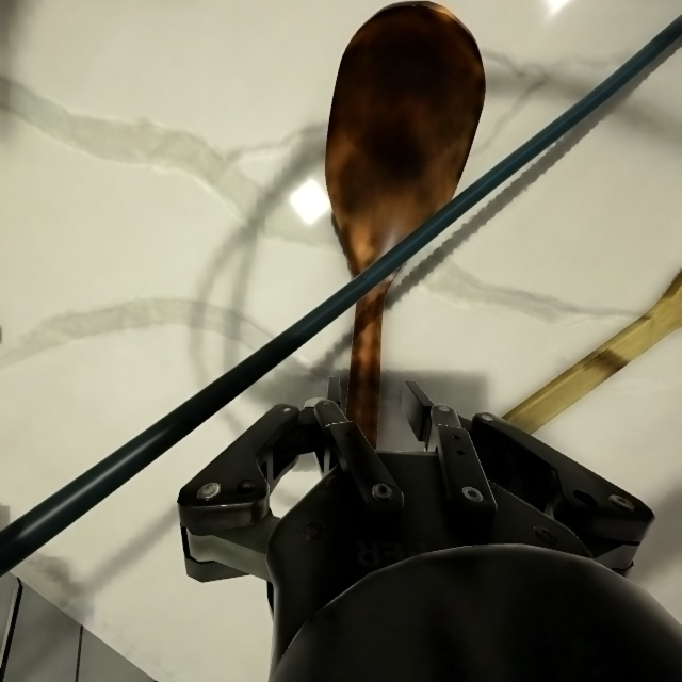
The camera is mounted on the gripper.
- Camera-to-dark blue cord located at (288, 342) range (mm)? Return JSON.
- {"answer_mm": 89}
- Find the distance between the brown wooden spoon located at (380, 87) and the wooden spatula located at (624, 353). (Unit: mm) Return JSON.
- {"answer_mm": 237}
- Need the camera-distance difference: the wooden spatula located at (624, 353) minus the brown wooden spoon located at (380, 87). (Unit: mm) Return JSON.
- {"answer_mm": 69}
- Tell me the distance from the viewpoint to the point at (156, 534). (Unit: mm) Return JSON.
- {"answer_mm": 206}
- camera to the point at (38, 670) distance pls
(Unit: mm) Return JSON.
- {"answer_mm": 191}
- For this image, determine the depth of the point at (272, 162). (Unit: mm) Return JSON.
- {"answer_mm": 159}
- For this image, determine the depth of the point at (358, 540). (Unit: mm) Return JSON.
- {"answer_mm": 62}
